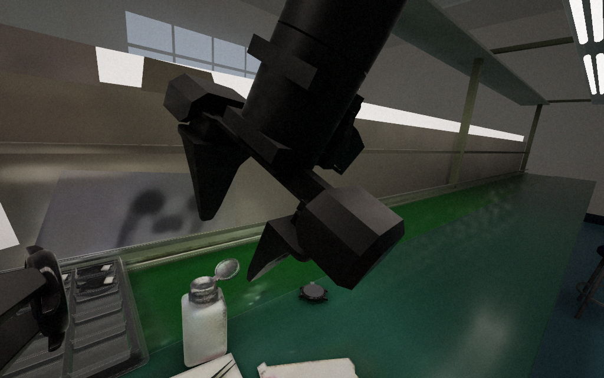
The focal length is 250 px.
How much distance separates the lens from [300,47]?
0.117 m

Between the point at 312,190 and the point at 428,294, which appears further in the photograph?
the point at 428,294

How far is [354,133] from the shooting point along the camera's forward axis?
18.1cm

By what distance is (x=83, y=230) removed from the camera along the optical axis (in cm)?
48.4

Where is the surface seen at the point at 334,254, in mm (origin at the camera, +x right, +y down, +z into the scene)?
(14, 29, 110)

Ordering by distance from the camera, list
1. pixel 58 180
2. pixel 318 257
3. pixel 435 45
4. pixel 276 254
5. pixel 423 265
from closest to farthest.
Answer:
1. pixel 318 257
2. pixel 276 254
3. pixel 58 180
4. pixel 423 265
5. pixel 435 45

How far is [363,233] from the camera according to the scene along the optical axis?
108mm

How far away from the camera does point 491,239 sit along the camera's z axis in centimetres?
81.2

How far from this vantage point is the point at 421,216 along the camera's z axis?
3.392ft

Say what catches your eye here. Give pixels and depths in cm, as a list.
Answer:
- white dispenser bottle (210, 335): 31.4 cm

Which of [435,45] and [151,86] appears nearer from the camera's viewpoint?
[151,86]

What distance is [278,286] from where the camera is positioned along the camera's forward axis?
503mm

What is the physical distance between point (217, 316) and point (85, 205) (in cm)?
38.7

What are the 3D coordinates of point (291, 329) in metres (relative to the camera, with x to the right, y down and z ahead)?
(-0.017, 0.218, 0.385)

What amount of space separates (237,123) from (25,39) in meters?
0.530

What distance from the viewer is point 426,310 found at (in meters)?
0.451

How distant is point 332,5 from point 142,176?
0.583 meters

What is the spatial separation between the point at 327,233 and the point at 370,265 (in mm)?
23
